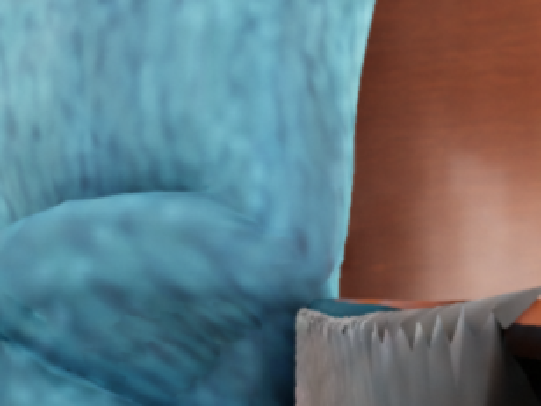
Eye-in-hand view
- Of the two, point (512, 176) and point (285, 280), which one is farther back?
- The farther one is point (512, 176).
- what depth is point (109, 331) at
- Estimated at 6.6 cm.
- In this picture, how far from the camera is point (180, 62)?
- I'd estimate 7.4 cm.
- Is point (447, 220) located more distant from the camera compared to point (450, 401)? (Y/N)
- Y
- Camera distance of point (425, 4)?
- Roughly 12.3 cm.
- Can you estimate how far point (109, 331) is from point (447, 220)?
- 6.8 cm or so.
